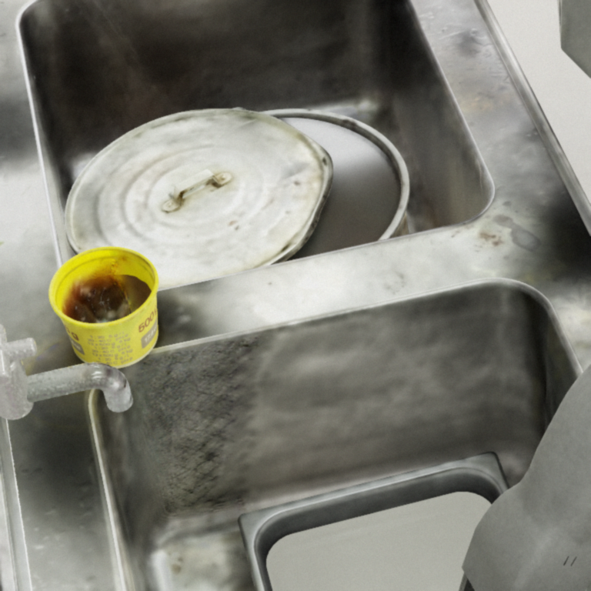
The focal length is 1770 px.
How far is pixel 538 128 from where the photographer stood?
7.197ft

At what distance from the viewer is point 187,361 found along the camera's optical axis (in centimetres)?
200.6

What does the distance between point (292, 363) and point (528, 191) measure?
1.163ft

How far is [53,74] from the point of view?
2.568 metres

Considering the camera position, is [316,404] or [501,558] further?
[316,404]

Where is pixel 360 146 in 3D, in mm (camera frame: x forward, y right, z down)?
(2442, 90, -205)

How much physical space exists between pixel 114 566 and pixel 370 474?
19.88 inches

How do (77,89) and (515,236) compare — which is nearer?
(515,236)

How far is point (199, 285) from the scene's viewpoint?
205.4 centimetres

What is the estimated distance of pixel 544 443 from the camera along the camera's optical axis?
1.670 meters

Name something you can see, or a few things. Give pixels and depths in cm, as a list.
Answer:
- yellow plastic tub [112, 332]: 192.1 cm

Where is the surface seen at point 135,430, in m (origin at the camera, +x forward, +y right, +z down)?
(2.058, -0.186, 0.157)

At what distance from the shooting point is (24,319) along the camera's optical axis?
204.1cm

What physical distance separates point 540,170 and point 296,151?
1.363 ft

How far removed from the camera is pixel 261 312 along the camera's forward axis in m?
2.015

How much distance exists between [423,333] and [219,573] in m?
0.390

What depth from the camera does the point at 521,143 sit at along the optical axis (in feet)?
7.141

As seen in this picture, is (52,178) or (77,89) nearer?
(52,178)
